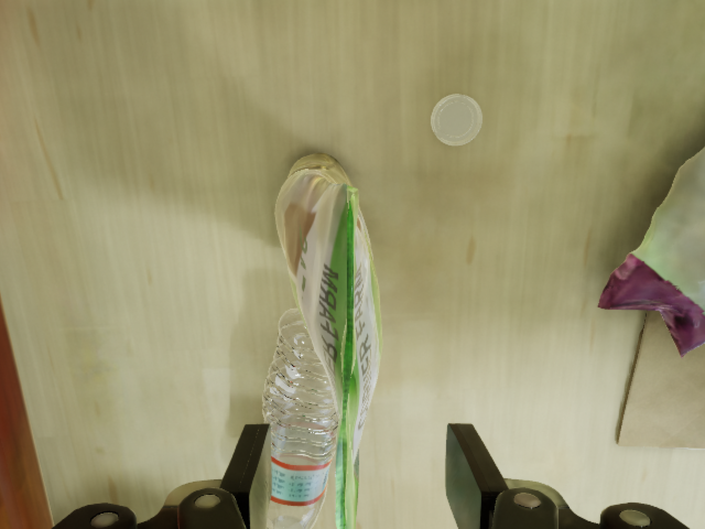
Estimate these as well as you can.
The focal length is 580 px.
The distance between the camera and the translucent bottle cap near x=449, y=123 comes out to 352 mm.
The crumpled snack bag near x=684, y=290 and the translucent bottle cap near x=449, y=123 sit about 164 mm from each other.
Along the camera's viewing axis, the crumpled snack bag near x=684, y=290 is 336 mm out.
Relative to the camera, the spot at x=15, y=389 sits at a depth of 277 mm.
The estimated depth of the spot at x=80, y=278 from the camera is 382 mm.
In this image, the depth of the spot at x=207, y=243 is roughly 376 mm.
Looking through the camera, the spot at x=62, y=287 is about 384 mm away.
The depth of the spot at x=574, y=265 is 390 mm.
